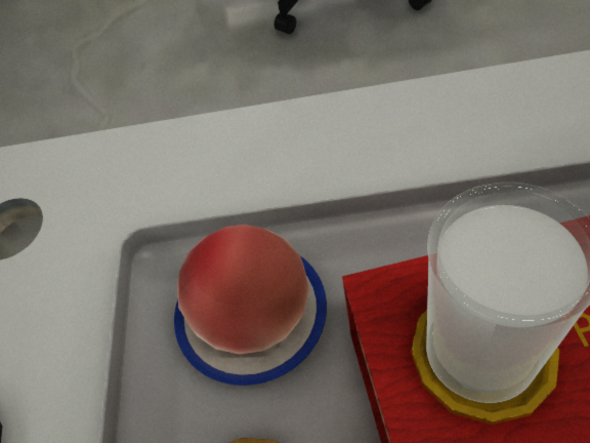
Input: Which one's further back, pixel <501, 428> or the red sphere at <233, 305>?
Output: the red sphere at <233, 305>
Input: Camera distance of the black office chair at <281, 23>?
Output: 67 inches
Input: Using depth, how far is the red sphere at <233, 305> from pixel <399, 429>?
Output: 4 inches
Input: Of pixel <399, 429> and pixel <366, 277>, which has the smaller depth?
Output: pixel <399, 429>
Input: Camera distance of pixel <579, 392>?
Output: 10 inches
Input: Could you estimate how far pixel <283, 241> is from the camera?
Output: 14 inches
